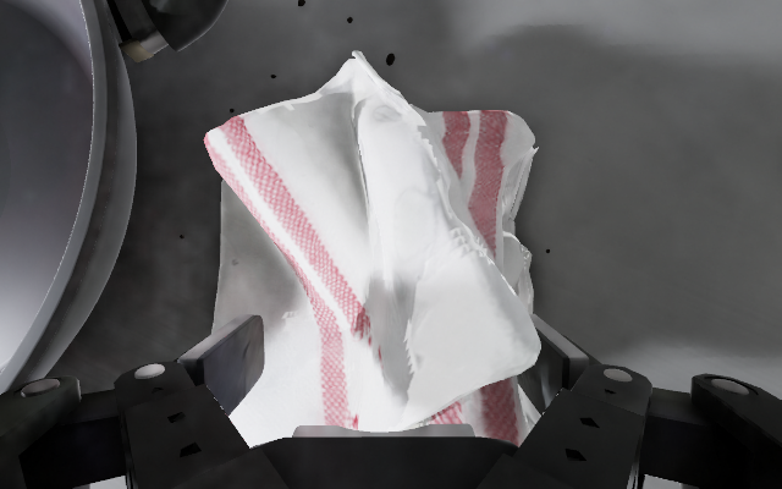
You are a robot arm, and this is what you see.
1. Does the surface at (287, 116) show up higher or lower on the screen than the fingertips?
higher
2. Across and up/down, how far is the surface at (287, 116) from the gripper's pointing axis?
38 mm to the left, 79 mm up
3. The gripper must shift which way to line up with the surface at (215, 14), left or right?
left
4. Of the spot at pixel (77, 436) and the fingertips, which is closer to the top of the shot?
the fingertips
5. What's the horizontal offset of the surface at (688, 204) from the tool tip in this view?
150 mm to the right
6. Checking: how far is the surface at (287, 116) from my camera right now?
130 mm
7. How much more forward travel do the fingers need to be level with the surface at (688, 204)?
45 mm
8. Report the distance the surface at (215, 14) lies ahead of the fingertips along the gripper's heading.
25 mm
